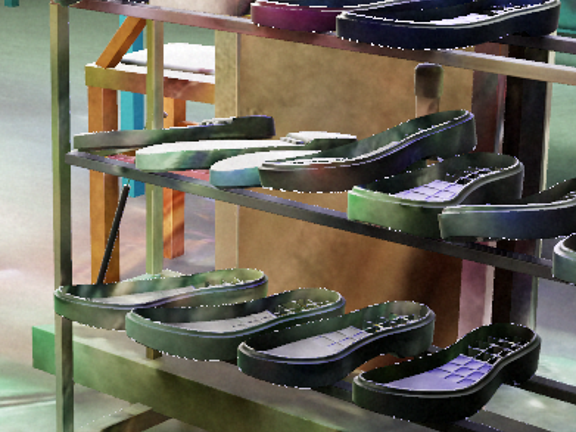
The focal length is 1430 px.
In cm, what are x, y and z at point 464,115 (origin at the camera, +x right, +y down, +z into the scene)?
(21.2, -12.0, 171.2)

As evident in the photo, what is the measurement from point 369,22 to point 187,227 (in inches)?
72.13

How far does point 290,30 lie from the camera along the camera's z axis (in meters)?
1.540

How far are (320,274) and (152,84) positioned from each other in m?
0.437

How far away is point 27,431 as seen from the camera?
7.213 feet

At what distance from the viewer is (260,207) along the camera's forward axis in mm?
1668

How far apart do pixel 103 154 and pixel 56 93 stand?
0.369ft

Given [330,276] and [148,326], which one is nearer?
[148,326]

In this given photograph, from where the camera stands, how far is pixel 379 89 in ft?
6.861

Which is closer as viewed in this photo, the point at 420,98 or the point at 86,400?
the point at 420,98

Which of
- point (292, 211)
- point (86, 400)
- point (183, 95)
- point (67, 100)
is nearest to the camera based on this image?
point (292, 211)

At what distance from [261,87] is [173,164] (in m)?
0.459

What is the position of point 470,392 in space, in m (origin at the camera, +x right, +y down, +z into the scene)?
(0.201, 0.195, 1.570)

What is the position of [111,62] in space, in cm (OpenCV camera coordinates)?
(-32.3, -28.1, 264.9)

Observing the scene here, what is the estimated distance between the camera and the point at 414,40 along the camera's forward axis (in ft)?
4.746

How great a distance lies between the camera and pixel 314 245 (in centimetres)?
220.4

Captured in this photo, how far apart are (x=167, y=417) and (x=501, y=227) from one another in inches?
32.67

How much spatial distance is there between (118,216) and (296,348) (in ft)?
1.632

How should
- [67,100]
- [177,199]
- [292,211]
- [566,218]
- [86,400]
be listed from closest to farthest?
[566,218] → [292,211] → [67,100] → [86,400] → [177,199]

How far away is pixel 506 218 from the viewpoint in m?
1.415

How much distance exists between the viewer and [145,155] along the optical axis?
1.753 meters

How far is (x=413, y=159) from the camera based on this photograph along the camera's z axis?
1.667 metres

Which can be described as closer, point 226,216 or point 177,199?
point 226,216
